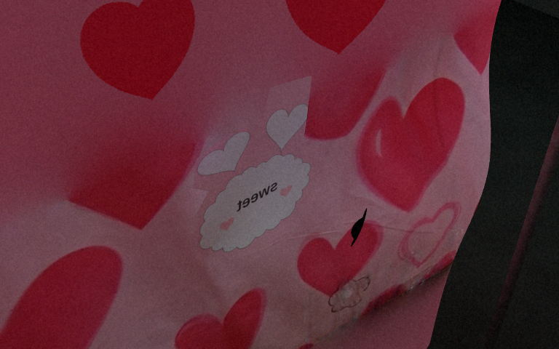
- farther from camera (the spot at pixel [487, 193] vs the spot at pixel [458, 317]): The spot at pixel [487, 193].
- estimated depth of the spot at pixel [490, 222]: 7.9 ft.
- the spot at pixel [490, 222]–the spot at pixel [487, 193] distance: 0.6 ft.
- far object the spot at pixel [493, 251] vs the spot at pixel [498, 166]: The spot at pixel [498, 166].
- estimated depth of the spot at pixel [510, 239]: 7.7 ft.
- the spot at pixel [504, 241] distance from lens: 7.6 ft.
